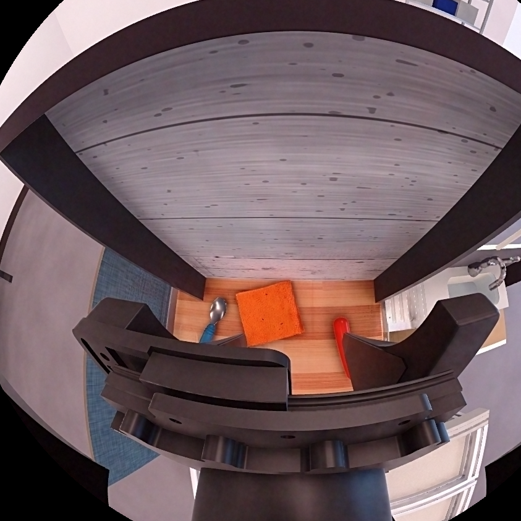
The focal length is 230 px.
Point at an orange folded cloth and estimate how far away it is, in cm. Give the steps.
Position in the image: (274, 307)
Edges: (241, 320), (297, 306)
Span in pixels = √((297 - 241)² + (320 - 306)²) = 58 px
Real span ≈ 10.0 cm
Distance from the camera = focal length · real span / span in pixels = 230 · 10.0 / 58 = 39.7 cm
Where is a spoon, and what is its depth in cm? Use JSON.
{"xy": [217, 309], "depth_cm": 38.1}
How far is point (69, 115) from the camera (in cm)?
8.0
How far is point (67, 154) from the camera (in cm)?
10.0
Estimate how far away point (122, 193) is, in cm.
16.1
